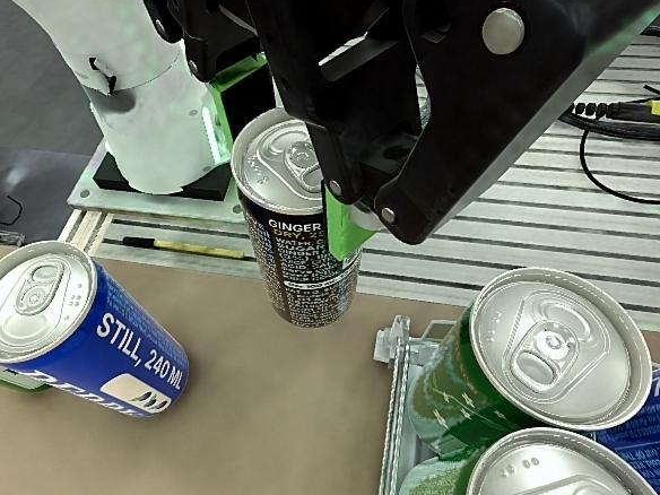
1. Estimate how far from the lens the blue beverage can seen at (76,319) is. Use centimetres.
The blue beverage can seen at (76,319) sits about 14.9 cm away.
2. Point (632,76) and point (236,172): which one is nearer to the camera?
Going with point (236,172).
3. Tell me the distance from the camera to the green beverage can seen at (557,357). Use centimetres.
I'd say 13.7 cm.
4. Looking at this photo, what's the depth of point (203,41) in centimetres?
11.1 cm from the camera.
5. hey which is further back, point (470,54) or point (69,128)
Point (69,128) is deeper.
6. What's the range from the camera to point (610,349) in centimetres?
Point (610,349) sits about 13.9 cm away.
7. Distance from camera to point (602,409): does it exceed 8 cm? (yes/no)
Yes
